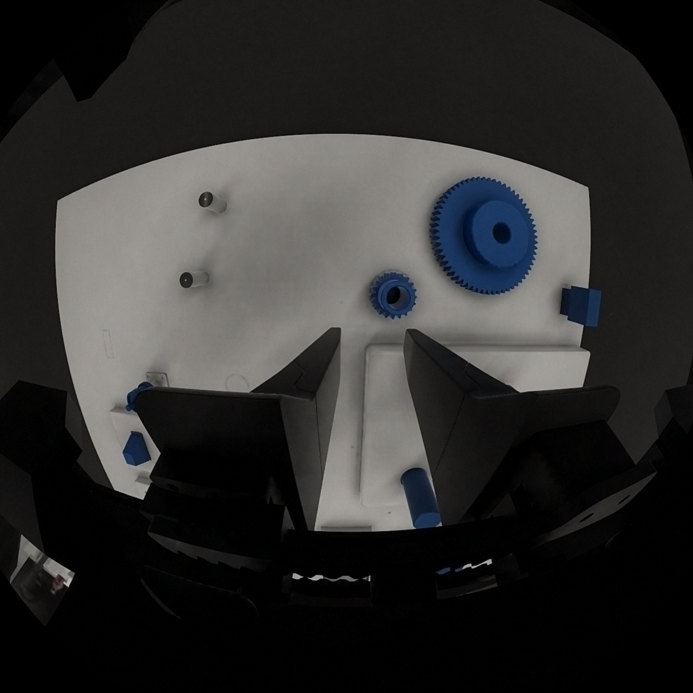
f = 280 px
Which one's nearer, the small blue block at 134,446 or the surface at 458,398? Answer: The surface at 458,398.
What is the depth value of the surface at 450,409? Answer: 7.1 cm.
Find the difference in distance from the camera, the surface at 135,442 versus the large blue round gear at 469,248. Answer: 2.4 cm.
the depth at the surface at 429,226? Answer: 13.2 cm.
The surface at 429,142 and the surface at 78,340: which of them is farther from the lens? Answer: The surface at 78,340.
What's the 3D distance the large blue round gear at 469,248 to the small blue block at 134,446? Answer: 23.2 cm.
